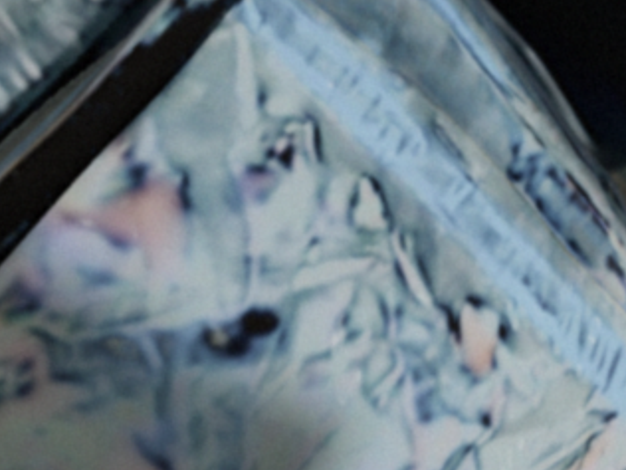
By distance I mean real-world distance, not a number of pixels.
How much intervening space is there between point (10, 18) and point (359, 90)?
0.14 m

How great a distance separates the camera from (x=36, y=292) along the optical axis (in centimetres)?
19.5

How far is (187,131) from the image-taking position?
0.22 meters

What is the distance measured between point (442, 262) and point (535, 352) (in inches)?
2.65

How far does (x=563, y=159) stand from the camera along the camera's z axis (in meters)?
0.29

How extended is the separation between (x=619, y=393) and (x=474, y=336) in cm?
10.1

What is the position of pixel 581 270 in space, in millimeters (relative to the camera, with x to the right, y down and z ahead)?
(127, 20, 295)

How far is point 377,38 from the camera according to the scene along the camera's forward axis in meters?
0.25

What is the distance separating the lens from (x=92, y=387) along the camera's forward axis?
0.651 feet

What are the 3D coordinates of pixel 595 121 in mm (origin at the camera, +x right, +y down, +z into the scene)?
(138, -50, 298)

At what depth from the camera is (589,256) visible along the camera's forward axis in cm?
29.9

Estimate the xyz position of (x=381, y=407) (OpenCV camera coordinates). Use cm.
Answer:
(2.6, 6.4, 24.1)

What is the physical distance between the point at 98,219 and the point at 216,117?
0.05 meters

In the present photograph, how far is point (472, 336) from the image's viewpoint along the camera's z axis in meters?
0.26

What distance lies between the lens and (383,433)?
9.49 inches

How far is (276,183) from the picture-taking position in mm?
229
